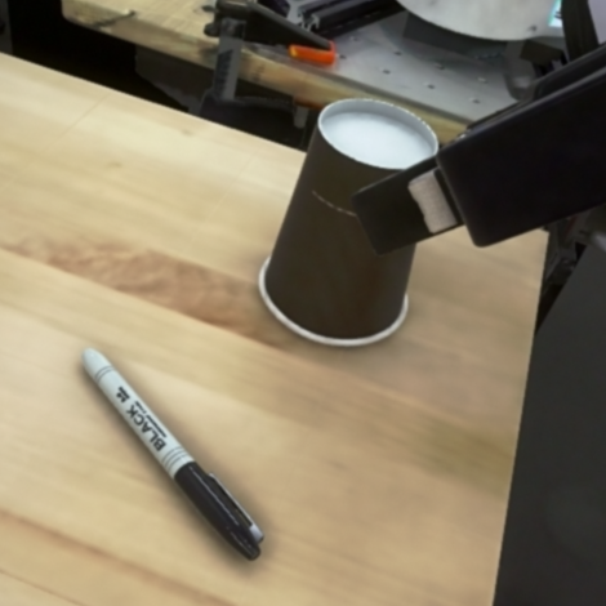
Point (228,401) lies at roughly 38 cm from the camera.
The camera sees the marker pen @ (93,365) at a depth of 37 cm.
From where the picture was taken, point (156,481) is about 34 cm away.
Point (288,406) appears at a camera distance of 38 cm.
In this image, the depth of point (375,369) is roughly 41 cm.
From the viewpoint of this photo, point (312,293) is 41 cm away.
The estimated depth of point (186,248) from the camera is 46 cm.
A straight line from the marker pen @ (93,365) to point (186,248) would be 11 cm long.
